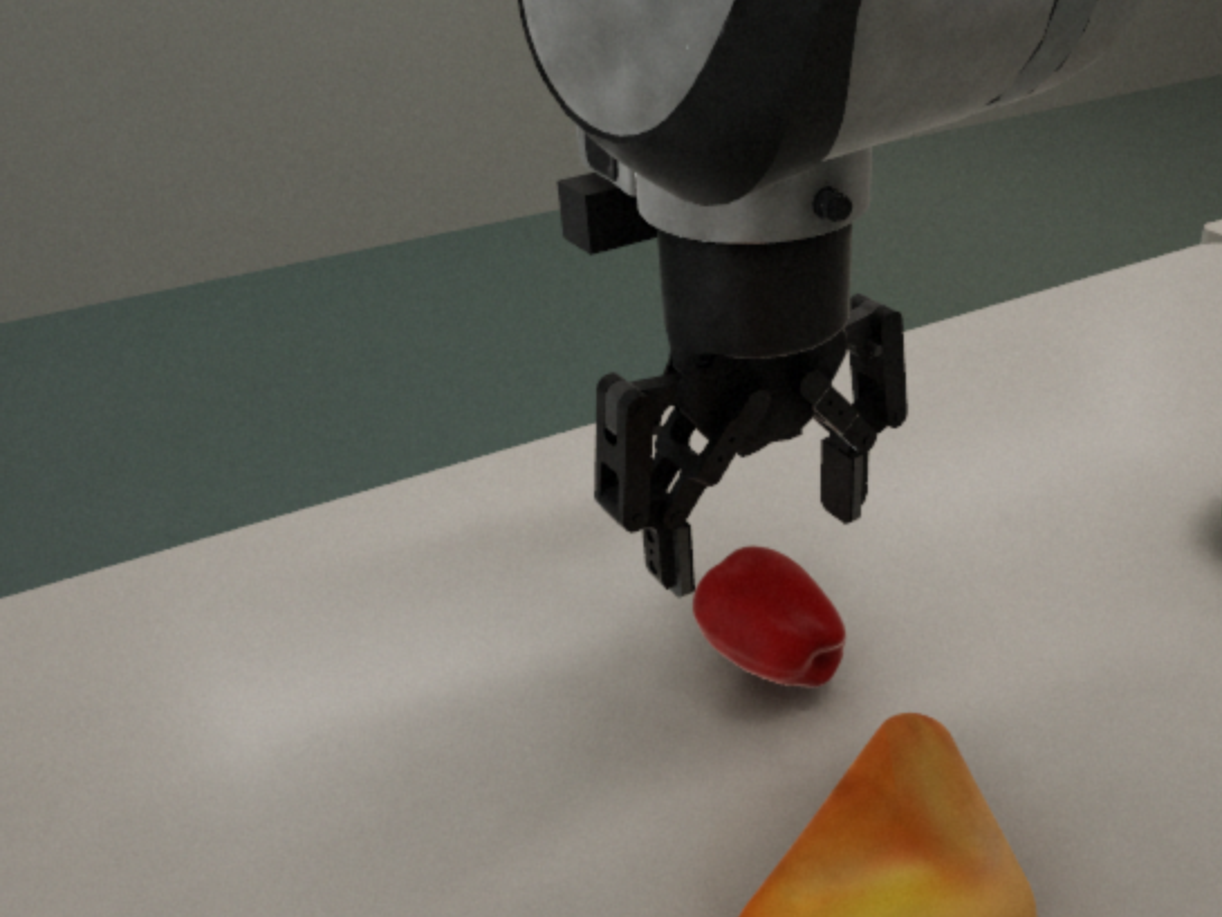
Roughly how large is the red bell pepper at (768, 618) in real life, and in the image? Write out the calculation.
True span: about 7.3 cm
Opposite edges: (715, 565), (829, 679)
Span in pixels = sqrt((829 - 715)^2 + (679 - 565)^2) = 161 px
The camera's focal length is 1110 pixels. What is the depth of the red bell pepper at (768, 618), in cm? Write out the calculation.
Distance = focal length * true span / span in pixels = 1110 * 7.3 / 161 = 50.3 cm
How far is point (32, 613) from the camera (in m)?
0.589
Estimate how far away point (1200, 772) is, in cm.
47.9
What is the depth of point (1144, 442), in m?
0.710
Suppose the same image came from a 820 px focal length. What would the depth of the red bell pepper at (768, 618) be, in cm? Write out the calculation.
Distance = focal length * true span / span in pixels = 820 * 7.3 / 161 = 37.2 cm
